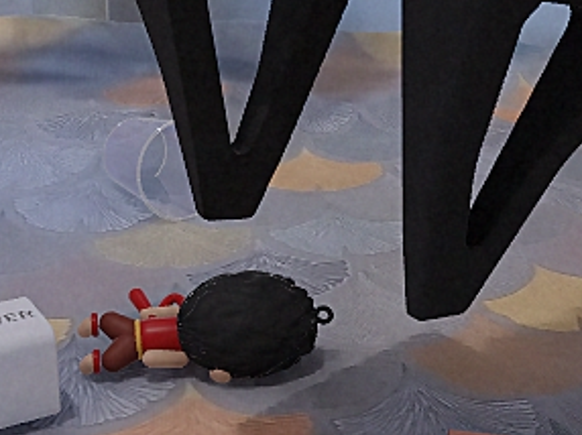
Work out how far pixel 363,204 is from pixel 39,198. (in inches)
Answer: 5.1 in
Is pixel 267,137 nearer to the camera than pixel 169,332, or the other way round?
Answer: pixel 267,137
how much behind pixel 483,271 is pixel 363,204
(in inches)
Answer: 10.0 in
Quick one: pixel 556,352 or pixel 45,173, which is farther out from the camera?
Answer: pixel 45,173
